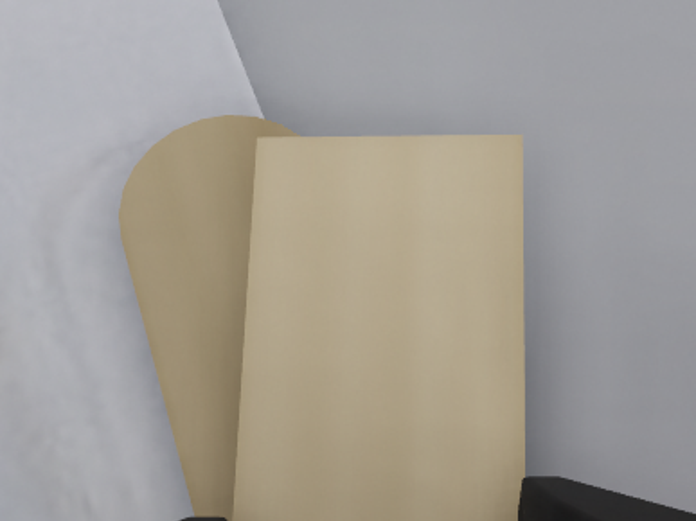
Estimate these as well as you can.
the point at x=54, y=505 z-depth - 16.1 cm
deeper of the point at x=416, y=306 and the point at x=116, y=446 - the point at x=116, y=446
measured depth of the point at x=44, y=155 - 17.6 cm
